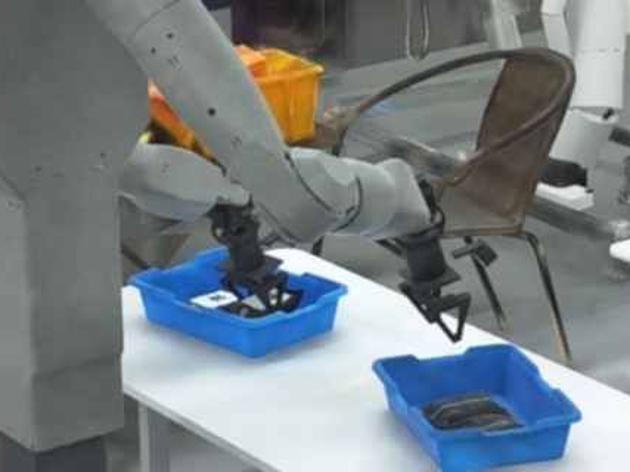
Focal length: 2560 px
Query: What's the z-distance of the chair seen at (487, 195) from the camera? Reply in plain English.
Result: Roughly 6.11 m from the viewpoint.
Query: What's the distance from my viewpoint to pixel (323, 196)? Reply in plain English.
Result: I'd estimate 3.29 m.
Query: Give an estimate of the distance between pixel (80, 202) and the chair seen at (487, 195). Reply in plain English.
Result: I get 2.59 m.
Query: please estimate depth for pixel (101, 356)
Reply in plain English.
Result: Looks like 3.72 m.
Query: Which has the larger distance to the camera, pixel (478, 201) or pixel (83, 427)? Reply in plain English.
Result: Pixel (478, 201).
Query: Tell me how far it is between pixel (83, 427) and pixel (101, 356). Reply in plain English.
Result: ~0.11 m
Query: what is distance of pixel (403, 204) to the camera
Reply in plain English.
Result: Pixel (403, 204) sits about 3.58 m away.
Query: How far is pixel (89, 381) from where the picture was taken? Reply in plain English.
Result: Approximately 3.73 m.
